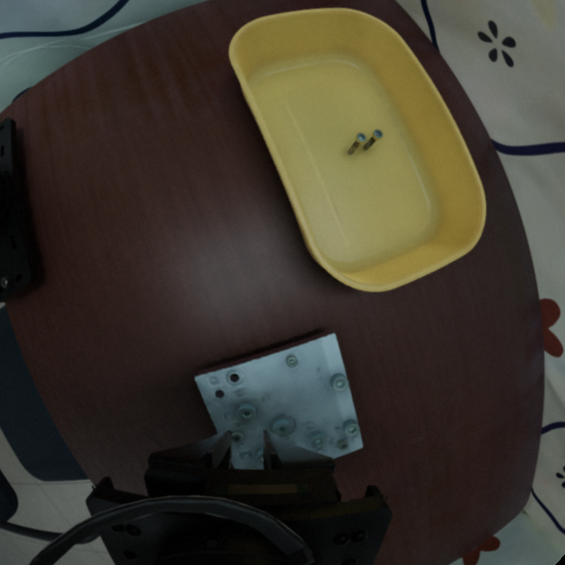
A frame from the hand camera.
Question: how much to nudge the hand left or right for the yellow plastic storage box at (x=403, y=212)
(in m)
Answer: Right by 0.139 metres

Question: Determine the axial distance between the fingertips and the yellow plastic storage box. (in m)
Answer: 0.074 metres

Question: Is the surface at (x=153, y=60) on the gripper's right or left side?
Answer: Left

